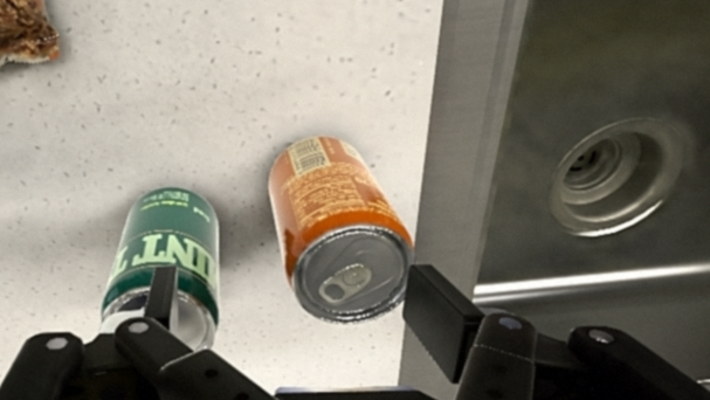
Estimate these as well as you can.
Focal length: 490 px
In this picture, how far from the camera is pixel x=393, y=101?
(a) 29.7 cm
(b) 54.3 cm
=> a
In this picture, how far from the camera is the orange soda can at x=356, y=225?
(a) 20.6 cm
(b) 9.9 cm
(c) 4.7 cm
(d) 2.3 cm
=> a
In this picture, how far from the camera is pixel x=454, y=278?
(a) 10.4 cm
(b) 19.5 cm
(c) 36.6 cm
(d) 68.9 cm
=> c
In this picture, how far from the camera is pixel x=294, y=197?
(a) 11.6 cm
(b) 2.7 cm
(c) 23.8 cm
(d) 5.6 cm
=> c
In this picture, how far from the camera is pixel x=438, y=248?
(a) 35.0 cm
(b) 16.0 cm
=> a
